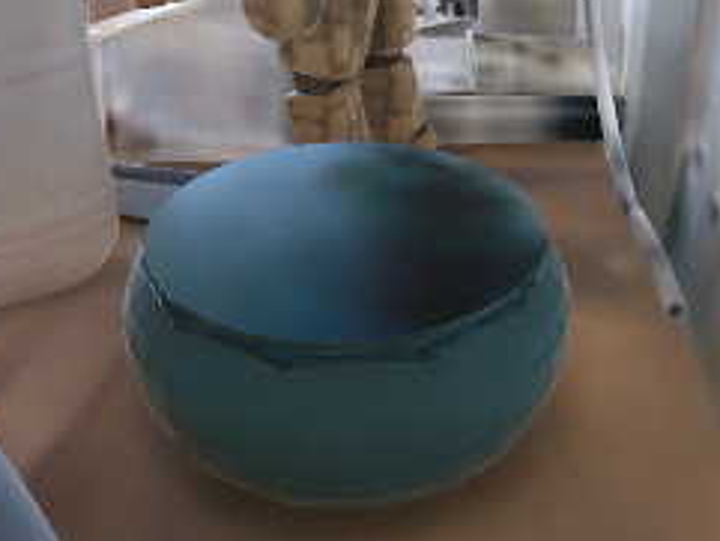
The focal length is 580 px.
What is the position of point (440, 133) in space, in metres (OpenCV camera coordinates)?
(0.034, -0.057, 0.236)

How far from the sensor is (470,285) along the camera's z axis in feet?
0.30

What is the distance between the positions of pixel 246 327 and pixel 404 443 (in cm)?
2.9

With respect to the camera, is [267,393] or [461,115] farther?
[461,115]

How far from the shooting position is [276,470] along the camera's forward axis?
8.5 centimetres

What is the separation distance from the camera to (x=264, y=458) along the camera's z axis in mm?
85

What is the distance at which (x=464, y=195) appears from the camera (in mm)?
117

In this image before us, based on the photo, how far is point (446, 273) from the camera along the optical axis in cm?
9.3

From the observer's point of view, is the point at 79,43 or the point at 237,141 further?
the point at 237,141

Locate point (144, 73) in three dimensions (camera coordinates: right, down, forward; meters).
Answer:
(-0.087, -0.079, 0.214)

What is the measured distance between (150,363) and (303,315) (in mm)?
29

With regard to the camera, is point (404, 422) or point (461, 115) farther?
point (461, 115)

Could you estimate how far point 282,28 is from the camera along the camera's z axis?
0.13m

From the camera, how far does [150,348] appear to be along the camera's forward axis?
9.2cm

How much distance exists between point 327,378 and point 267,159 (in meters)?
0.07

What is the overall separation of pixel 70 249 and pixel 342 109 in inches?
3.68

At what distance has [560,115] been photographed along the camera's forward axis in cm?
23.4
